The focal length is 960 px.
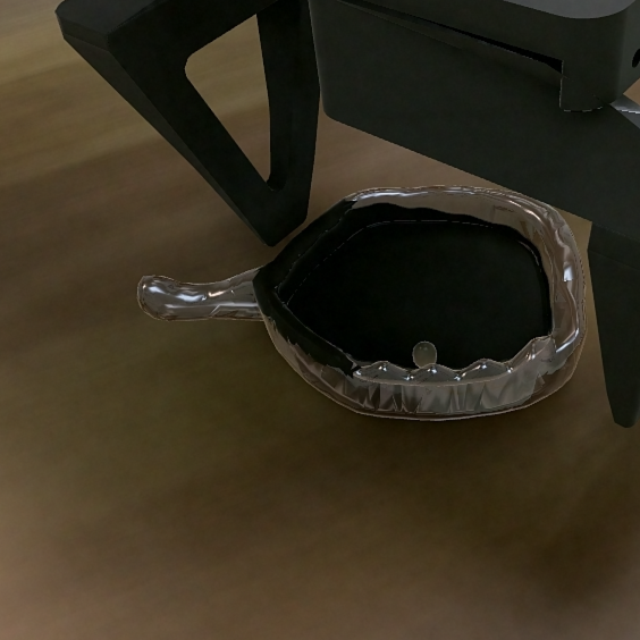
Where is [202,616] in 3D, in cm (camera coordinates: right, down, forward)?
(-2.4, 6.0, 19.2)

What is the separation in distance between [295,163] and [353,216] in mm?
20

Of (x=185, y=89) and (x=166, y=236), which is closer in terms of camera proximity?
(x=185, y=89)

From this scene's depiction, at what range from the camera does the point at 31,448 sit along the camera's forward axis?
22.8cm

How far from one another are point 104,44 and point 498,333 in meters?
0.106

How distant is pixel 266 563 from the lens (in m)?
0.199

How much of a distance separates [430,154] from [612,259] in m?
0.031

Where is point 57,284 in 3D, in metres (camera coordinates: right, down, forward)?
(-0.073, -0.010, 0.269)

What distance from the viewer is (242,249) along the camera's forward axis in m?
0.271

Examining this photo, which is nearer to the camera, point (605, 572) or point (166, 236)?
point (605, 572)

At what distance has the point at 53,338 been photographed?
25.4cm

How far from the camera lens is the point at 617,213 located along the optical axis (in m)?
0.127

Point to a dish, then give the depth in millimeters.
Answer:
[447, 260], 242 millimeters

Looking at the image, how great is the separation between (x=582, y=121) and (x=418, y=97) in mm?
26

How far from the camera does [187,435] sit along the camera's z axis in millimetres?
226

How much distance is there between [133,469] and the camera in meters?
0.220

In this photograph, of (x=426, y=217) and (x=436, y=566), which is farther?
(x=426, y=217)

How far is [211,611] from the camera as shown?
0.193 m
